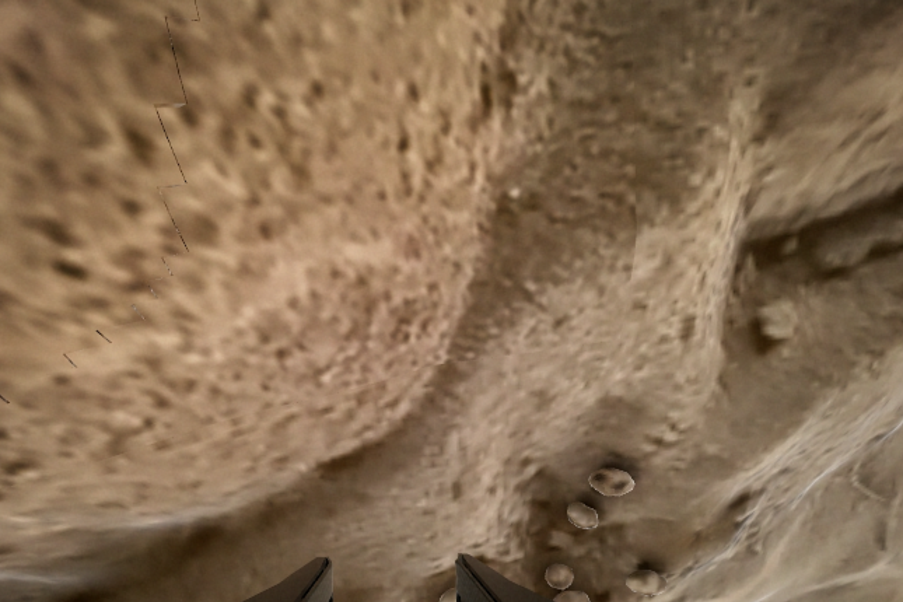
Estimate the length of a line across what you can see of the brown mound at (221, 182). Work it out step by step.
Real size ≈ 14.2 cm
Endpoints: (182, 19), (277, 407)
Apparent size = √((277 - 182)² + (407 - 19)²) = 399 px
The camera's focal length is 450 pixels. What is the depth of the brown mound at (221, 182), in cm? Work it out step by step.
Distance = focal length · real size / apparent size = 450 · 14.2 / 399 = 16.0 cm
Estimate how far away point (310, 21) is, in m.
0.136
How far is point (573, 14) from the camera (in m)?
0.191
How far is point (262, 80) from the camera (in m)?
0.134
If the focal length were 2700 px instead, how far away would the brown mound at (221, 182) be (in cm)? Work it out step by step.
Distance = focal length · real size / apparent size = 2700 · 14.2 / 399 = 96.1 cm
